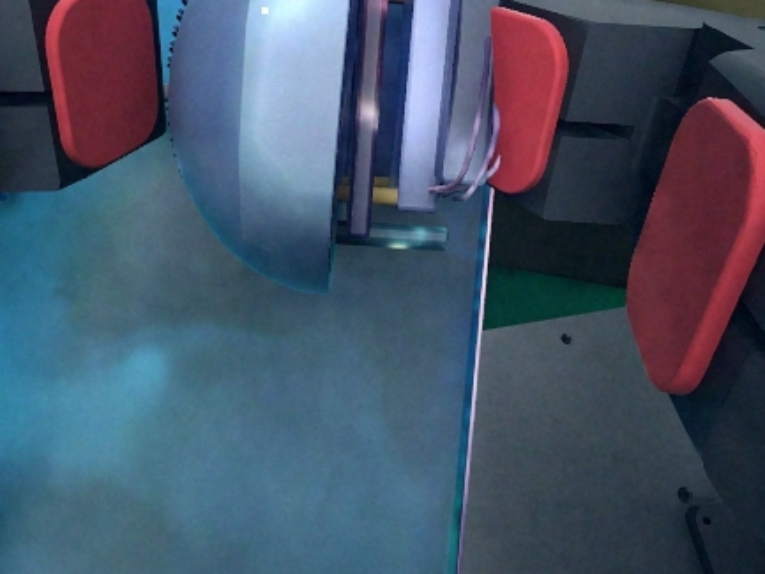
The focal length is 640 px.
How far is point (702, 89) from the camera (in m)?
0.085
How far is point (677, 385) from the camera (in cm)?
7.6
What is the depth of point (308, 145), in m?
0.117
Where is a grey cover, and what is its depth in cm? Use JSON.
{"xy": [281, 101], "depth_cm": 11.6}
